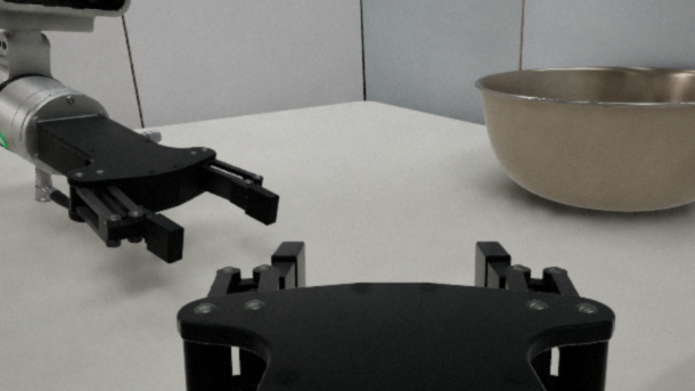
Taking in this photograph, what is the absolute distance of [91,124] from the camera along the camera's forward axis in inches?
13.47

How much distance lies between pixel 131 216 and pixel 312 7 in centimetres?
74.2

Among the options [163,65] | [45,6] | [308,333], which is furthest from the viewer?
[163,65]

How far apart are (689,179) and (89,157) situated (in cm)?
37.3

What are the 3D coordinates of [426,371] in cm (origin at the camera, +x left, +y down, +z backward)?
(-1.3, 2.8, -8.2)

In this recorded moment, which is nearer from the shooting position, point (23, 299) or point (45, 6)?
point (23, 299)

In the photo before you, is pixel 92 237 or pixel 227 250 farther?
pixel 92 237

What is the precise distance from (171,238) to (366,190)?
9.25 inches

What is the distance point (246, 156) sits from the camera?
1.964 feet

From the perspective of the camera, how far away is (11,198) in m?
0.492

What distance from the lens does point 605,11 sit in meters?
0.516

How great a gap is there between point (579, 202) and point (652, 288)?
0.339 feet

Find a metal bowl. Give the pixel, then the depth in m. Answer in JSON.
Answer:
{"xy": [599, 117], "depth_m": 0.318}

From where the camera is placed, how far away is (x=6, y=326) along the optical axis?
0.281m

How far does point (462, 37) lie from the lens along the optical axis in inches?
28.49

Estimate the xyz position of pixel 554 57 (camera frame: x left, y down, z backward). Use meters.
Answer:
(-0.240, -0.160, -0.584)

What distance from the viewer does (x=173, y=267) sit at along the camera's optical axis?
0.336m

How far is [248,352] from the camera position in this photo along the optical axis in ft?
0.370
